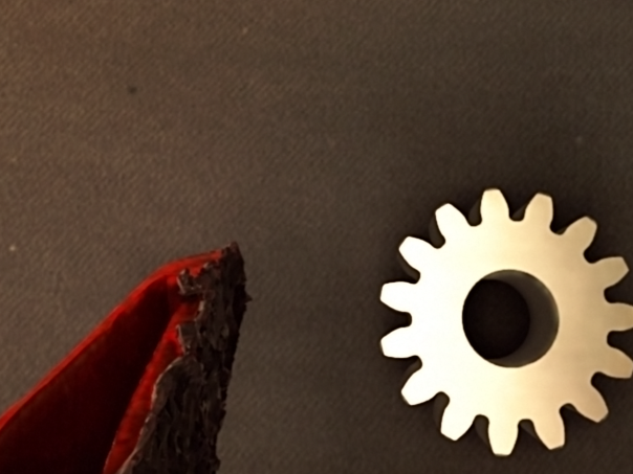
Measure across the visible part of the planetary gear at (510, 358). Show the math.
Actual size ≈ 3.7 cm
Endpoints: (510, 217), (510, 450)
Size in the image = 450 − 217 = 233 px
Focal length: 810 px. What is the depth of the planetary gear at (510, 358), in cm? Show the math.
Depth = focal length × actual size / size in the image = 810 × 3.7 / 233 = 12.9 cm
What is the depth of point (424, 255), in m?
0.13
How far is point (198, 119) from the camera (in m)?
0.16
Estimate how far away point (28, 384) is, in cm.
15.3
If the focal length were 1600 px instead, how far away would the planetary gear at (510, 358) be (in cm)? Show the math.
Depth = focal length × actual size / size in the image = 1600 × 3.7 / 233 = 25.4 cm
